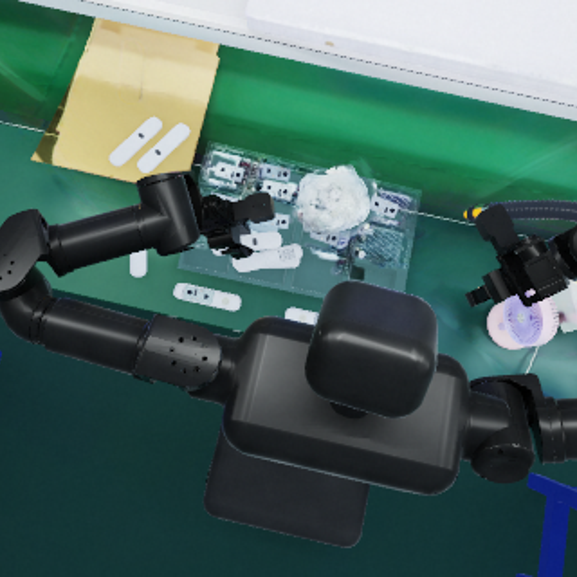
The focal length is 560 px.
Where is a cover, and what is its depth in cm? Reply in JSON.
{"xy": [154, 159], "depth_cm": 131.7}
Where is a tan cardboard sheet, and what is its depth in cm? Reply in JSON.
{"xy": [155, 82], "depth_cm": 136.7}
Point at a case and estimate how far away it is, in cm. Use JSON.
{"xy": [294, 255], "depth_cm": 126.6}
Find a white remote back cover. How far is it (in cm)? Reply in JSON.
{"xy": [118, 155], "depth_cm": 131.7}
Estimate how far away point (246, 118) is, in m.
1.399
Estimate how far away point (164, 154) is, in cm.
132.1
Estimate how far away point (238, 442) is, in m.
0.758
